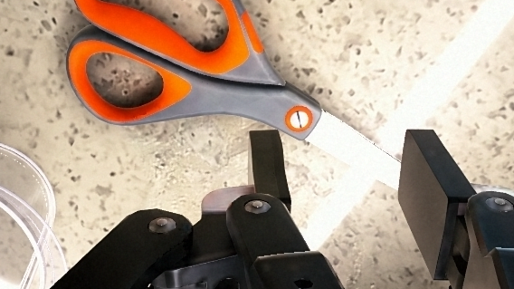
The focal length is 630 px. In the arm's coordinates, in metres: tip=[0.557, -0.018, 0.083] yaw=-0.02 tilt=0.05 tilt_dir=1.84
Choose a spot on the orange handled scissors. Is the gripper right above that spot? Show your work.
Orange handled scissors: at (271, 103)
Where the gripper would land: (299, 55)
Offset right in the image ~ -0.012 m
Offset up in the image ~ -0.017 m
Image right, in the arm's axes = (cos(yaw), sin(yaw)) = (cos(-0.02), sin(-0.02)) = (1.000, -0.020)
Image up, in the arm's axes = (-sin(yaw), cos(yaw)) = (0.020, 1.000)
Move = offset right * image right + offset up * image up = -0.012 * (1.000, -0.020) + (-0.017) * (0.020, 1.000) = (-0.012, -0.017) m
Goal = tip + move = (0.557, -0.018) + (-0.012, -0.017) = (0.545, -0.035) m
Length of the move = sqrt((-0.012)**2 + (-0.017)**2) = 0.021 m
Lined up (within 0.02 m)? 0.021 >= 0.02, so no
